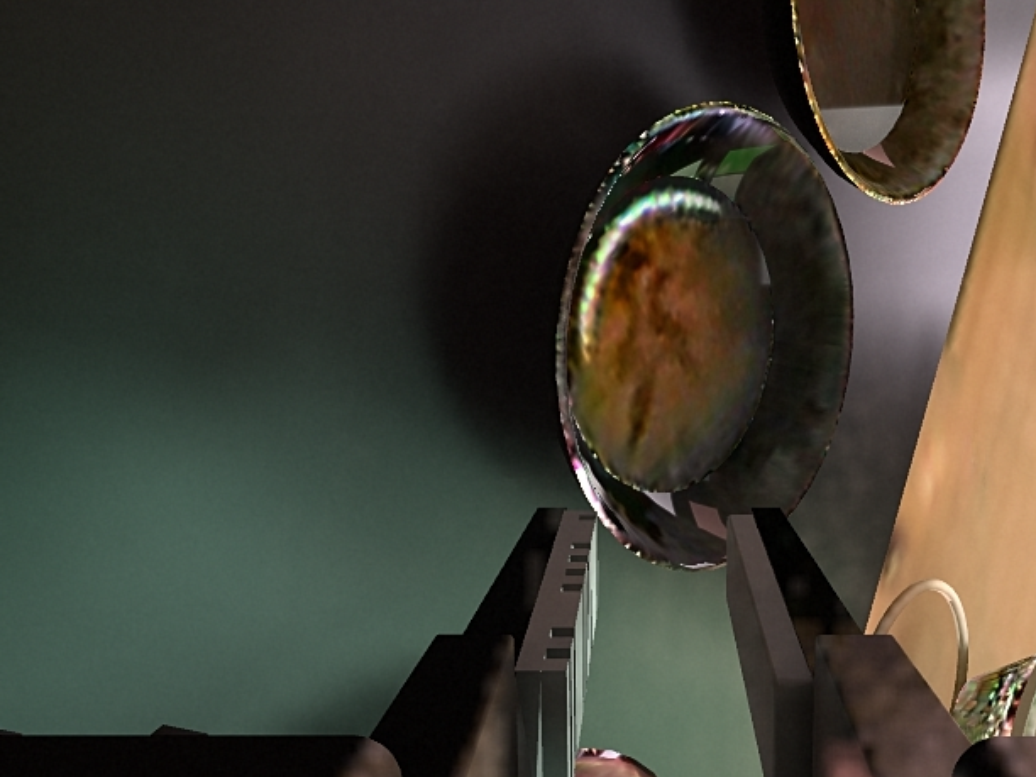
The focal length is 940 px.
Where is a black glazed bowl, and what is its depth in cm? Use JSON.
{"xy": [701, 246], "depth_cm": 18.2}
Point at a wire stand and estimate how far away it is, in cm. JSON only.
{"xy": [962, 623], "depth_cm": 31.6}
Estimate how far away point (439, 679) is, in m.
0.063
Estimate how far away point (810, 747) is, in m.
0.071
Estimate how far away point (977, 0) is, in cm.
23.3
